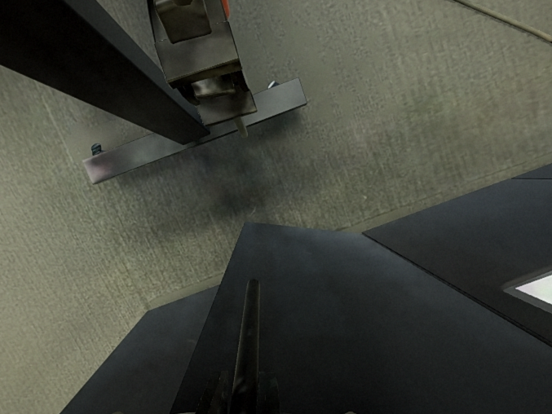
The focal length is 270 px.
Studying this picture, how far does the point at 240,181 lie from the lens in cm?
79.7

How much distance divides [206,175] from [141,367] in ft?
1.65

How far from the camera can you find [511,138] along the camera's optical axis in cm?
82.4

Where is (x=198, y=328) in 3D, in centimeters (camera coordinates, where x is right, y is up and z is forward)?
(-15.3, -23.9, 51.6)

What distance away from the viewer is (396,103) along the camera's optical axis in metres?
0.80

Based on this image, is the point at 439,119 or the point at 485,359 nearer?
the point at 485,359

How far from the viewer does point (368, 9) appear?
0.76 metres

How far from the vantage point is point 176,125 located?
51.5 cm

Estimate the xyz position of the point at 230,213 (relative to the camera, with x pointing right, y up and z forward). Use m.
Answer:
(-0.140, -0.021, 0.806)

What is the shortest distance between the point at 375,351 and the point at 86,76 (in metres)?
0.36

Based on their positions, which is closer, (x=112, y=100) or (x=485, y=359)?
(x=485, y=359)

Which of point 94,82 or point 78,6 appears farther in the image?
point 94,82

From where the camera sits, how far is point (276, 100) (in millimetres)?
690

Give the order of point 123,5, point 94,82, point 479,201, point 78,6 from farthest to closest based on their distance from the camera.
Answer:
1. point 123,5
2. point 479,201
3. point 94,82
4. point 78,6

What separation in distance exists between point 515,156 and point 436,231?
0.49 metres

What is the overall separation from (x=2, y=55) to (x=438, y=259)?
0.58 meters

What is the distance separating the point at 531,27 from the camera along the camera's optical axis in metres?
0.78

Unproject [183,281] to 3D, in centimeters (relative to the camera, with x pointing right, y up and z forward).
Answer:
(-28.9, -23.3, 82.2)

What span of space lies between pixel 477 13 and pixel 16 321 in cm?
164.2

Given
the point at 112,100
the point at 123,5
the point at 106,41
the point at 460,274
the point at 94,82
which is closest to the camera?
the point at 106,41

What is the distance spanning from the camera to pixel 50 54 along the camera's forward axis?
0.22 metres

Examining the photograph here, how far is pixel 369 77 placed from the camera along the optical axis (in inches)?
30.82

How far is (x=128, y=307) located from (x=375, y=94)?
0.98 metres
